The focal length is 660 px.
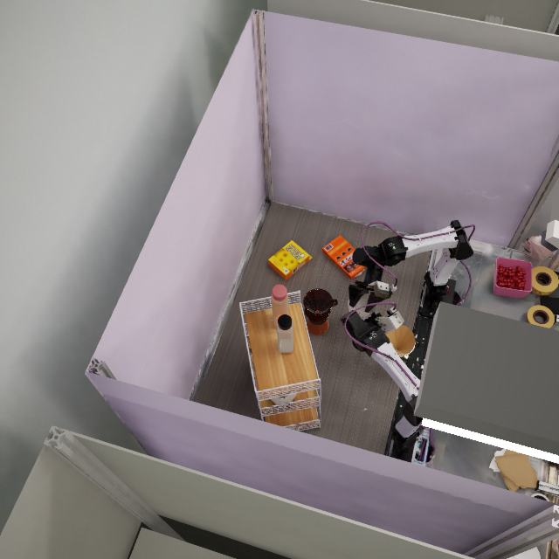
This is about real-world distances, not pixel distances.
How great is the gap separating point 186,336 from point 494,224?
1.30 m

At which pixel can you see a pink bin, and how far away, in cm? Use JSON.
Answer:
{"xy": [512, 282], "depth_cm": 254.0}

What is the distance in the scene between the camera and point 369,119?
2.30 meters

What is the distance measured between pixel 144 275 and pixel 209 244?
0.54m

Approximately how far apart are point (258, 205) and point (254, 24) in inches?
35.03

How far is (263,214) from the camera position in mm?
2820

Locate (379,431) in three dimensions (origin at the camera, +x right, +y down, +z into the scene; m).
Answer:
(0.355, 0.540, 2.325)

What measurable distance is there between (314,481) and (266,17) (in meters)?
1.39

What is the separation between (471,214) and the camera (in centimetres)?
259.1

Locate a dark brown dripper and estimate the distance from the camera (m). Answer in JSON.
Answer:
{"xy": [325, 304], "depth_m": 2.388}

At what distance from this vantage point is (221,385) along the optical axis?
2.42 meters

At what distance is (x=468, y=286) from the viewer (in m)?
2.60

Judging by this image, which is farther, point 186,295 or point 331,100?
point 331,100

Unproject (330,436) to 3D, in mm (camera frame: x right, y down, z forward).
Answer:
(181, 555, 2321)

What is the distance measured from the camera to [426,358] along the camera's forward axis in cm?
48.8

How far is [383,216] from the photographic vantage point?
9.055 ft

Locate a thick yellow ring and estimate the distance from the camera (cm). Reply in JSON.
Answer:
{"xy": [548, 286], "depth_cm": 253.6}

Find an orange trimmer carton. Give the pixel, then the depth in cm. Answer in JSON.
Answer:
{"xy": [337, 247], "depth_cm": 267.2}

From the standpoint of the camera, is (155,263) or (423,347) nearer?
(155,263)

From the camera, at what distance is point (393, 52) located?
2.02 meters

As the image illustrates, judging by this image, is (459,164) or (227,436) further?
(459,164)
